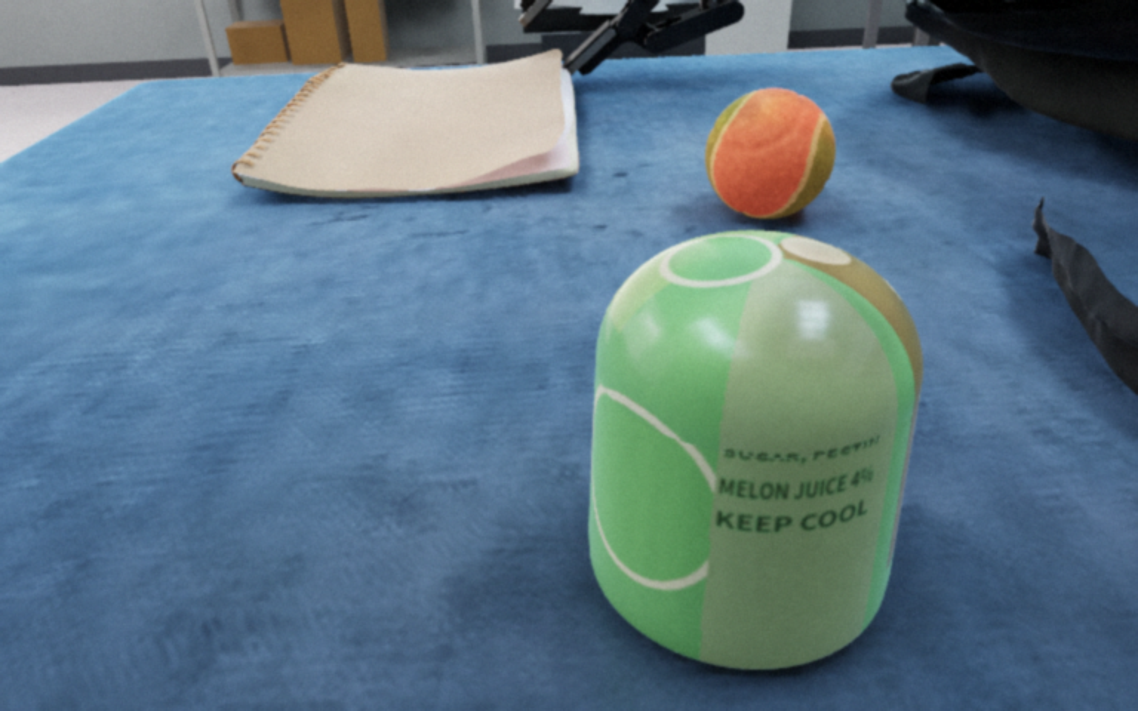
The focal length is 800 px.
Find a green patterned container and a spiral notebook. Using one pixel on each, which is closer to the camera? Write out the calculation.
Green patterned container: at (746, 541), depth ≈ 11.7 cm
Spiral notebook: at (368, 126), depth ≈ 37.5 cm
Compare the depths: 11.7 < 37.5
Closer to the camera: green patterned container
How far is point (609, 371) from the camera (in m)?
0.12
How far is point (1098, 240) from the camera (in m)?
0.28
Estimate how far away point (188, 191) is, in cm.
34.9
